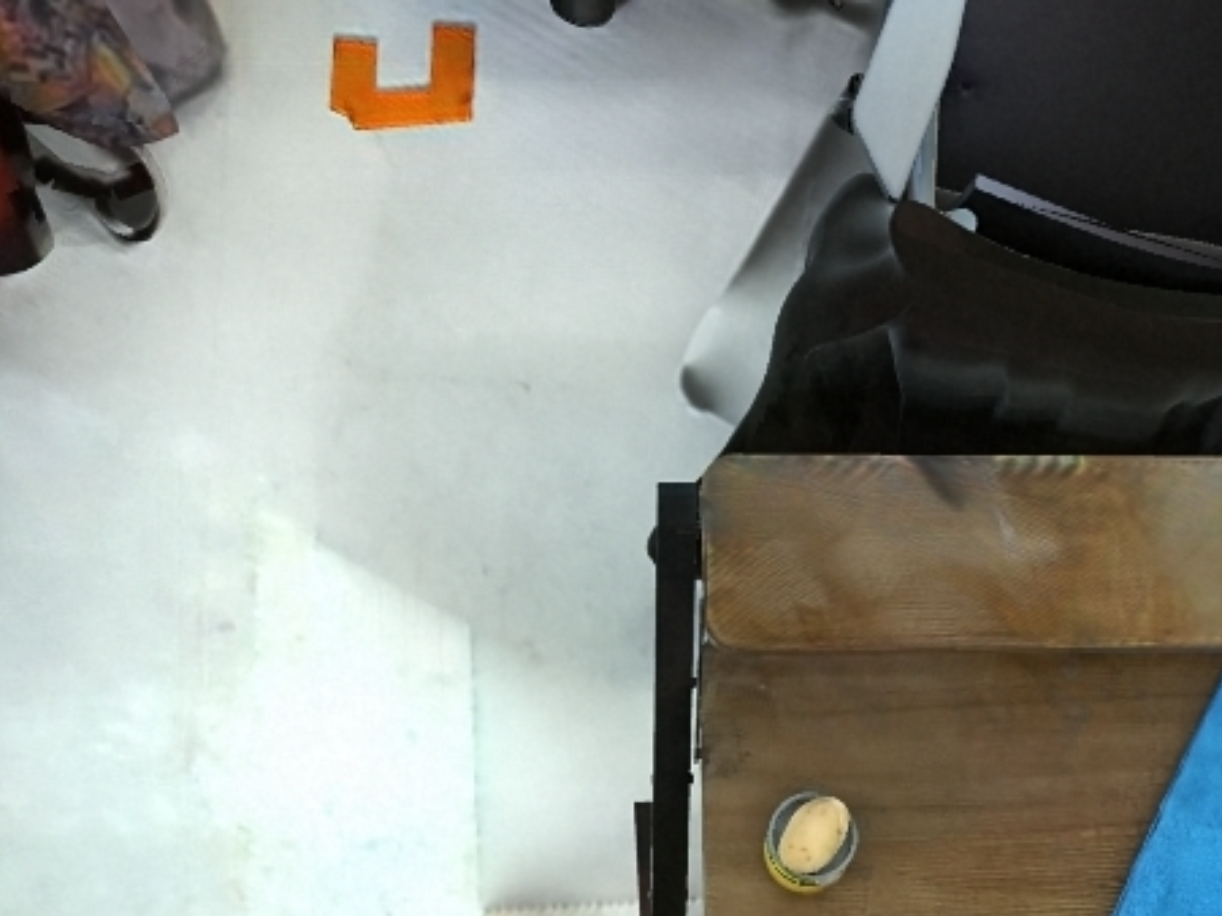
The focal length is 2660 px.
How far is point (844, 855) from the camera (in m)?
1.959
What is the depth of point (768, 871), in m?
1.998
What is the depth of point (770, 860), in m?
1.969
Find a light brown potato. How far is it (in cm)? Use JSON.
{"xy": [830, 825], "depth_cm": 193.2}
